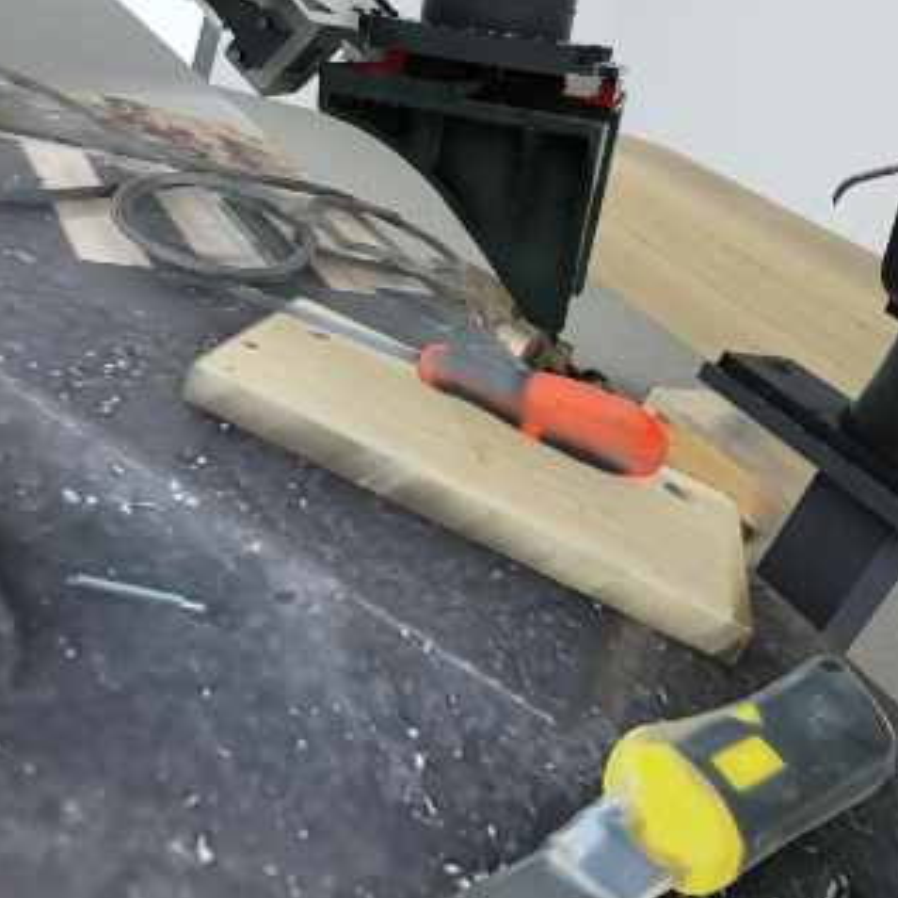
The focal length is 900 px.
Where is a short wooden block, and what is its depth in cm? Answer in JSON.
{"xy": [600, 518], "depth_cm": 33.6}
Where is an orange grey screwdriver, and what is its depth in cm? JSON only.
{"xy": [591, 419], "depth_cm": 35.8}
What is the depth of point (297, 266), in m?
0.49
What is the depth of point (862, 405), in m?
0.50
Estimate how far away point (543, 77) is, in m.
0.33
